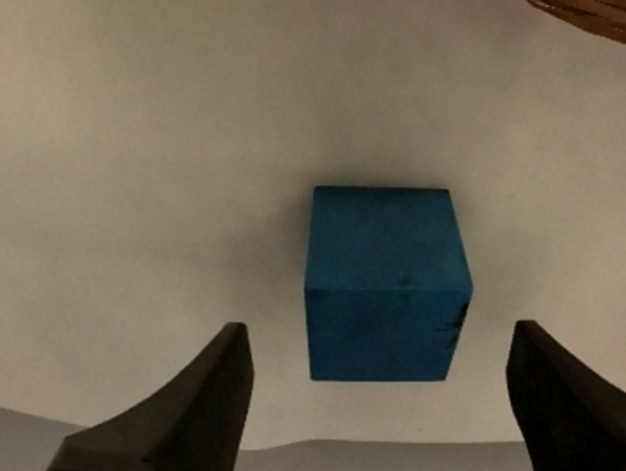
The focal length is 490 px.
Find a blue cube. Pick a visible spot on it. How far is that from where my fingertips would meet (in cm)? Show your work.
Where the fingertips would meet: at (381, 354), depth ≈ 14.4 cm
Blue cube: at (394, 261), depth ≈ 14.5 cm
Ahead = object depth - fingertip depth = 14.5 - 14.4 = 0.1 cm
Right of the fingertips ≈ 0.4 cm
Down from the fingertips ≈ -2.8 cm
Distance = √(ahead² + right² + down²) = √(0.1² + 0.4² + (-2.8)²) = 2.8 cm
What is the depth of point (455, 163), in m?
0.167
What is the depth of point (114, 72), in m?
0.140
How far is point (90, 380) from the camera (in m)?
0.270
